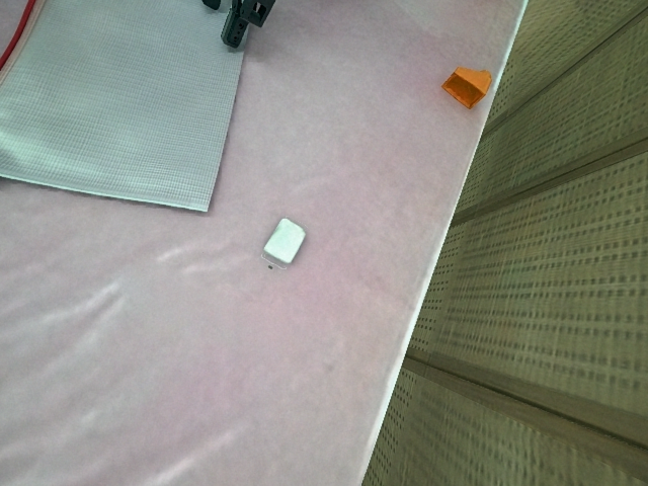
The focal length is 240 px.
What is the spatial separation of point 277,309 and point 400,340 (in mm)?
147

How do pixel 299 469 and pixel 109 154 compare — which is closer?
pixel 299 469

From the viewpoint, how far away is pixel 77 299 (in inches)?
9.05

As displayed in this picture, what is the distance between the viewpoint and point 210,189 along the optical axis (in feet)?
0.884

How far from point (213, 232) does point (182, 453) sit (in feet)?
0.683

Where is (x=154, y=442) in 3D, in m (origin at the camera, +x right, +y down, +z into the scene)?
(-0.152, 0.179, 0.216)

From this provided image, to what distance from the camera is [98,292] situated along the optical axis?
0.770 ft

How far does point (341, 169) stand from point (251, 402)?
0.932ft

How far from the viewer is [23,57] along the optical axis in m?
0.268

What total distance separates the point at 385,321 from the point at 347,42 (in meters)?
0.417

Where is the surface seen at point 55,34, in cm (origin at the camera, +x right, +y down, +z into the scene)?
(-31.4, -24.3, 28.2)

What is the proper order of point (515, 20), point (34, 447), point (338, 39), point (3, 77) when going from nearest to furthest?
point (34, 447), point (3, 77), point (338, 39), point (515, 20)

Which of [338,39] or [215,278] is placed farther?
[338,39]

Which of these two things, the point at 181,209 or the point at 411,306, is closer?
the point at 181,209

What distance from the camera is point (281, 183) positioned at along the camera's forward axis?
29.9cm

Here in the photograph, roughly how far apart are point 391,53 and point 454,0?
21.4cm

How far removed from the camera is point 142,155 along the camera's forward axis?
0.269 m

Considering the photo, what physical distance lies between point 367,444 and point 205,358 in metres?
0.188

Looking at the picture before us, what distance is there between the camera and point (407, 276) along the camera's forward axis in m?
0.304

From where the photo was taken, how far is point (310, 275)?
0.280 meters

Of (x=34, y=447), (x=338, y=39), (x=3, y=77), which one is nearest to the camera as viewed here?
(x=34, y=447)

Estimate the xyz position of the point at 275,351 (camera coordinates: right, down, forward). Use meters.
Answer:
(-0.050, 0.114, 0.254)

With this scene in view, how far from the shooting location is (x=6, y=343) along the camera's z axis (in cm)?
21.2
